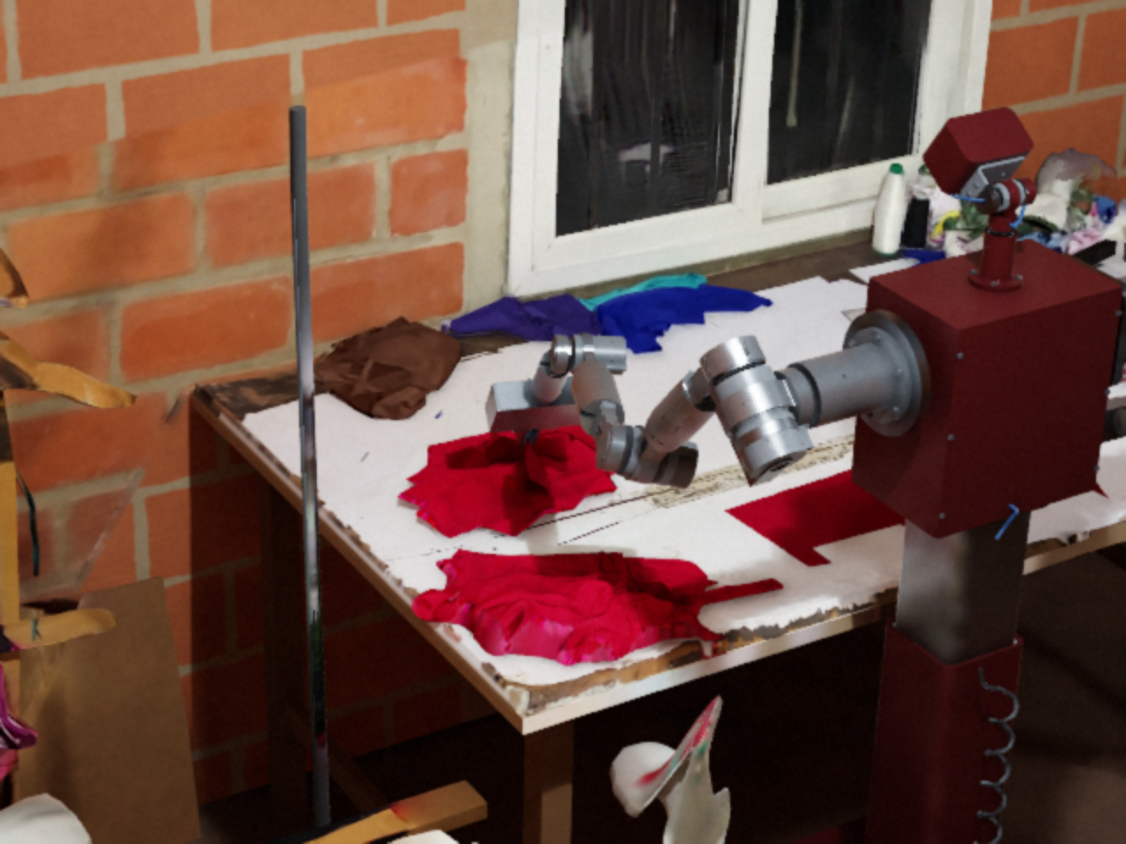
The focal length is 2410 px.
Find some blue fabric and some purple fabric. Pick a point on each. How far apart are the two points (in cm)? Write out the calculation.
Blue fabric: pixel (687, 305), depth ≈ 416.3 cm
Purple fabric: pixel (502, 315), depth ≈ 408.8 cm
Gap in the image plane ≈ 31.8 cm
Depth gap = 416.3 − 408.8 = 7.5 cm
Total distance = √(gap in the image plane² + depth gap²) = √(31.8² + 7.5²) = 32.7 cm
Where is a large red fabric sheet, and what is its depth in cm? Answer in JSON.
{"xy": [801, 524], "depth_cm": 353.9}
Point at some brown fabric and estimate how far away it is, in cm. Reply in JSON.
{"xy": [387, 375], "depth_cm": 389.7}
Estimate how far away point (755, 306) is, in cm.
421.3
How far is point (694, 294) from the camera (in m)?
4.180
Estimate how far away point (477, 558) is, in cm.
338.8
